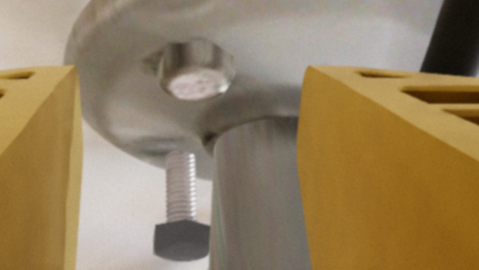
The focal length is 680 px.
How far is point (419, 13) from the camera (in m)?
0.090
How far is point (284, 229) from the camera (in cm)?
9.6
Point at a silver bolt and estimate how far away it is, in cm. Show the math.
Position in the image: (207, 70)
Endpoints: (157, 70), (235, 70)
Apparent size = 235 − 157 = 78 px
Physical size ≈ 1.1 cm
Depth = focal length × physical size / apparent size = 680 × 1.1 / 78 = 9.6 cm
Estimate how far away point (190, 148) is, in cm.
12.9
